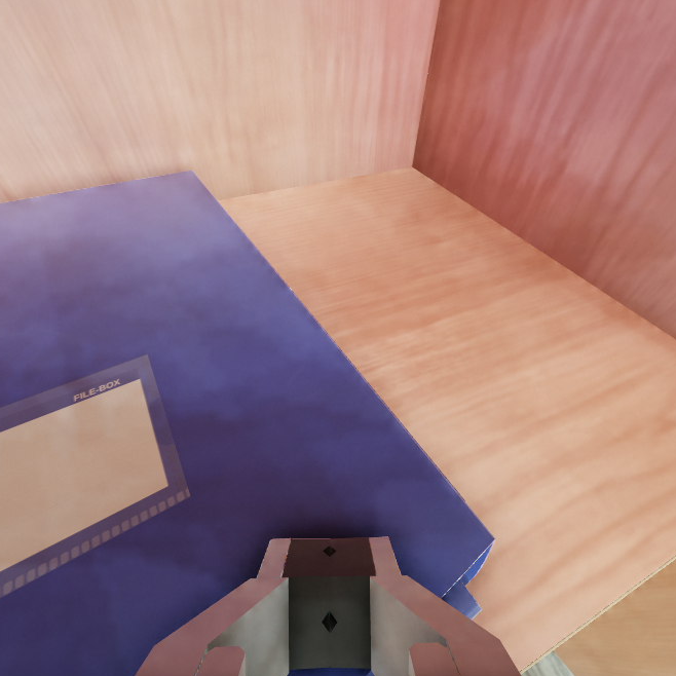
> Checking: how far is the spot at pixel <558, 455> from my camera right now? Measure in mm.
Approximately 144 mm.
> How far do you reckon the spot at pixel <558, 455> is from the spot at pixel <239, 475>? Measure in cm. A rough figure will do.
approx 14 cm
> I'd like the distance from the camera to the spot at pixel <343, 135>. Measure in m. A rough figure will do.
The camera is 0.32 m from the spot at pixel <343, 135>.
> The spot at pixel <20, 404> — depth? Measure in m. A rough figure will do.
0.11 m, roughly.
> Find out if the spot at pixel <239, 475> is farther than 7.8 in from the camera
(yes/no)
no
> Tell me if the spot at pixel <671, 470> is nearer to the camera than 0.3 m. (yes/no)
yes
